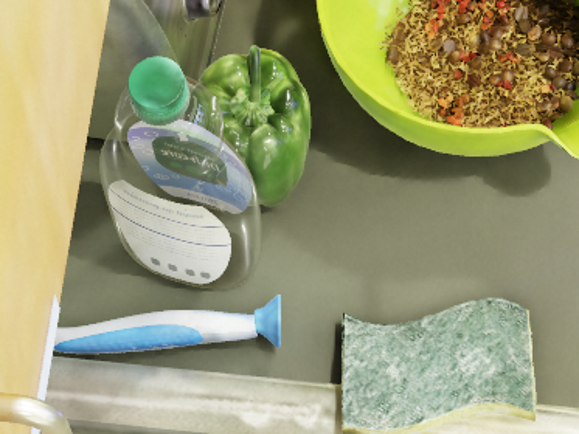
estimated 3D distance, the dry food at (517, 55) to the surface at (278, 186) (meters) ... 0.18
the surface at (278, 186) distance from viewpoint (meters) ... 1.36
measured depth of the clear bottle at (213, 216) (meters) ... 1.28
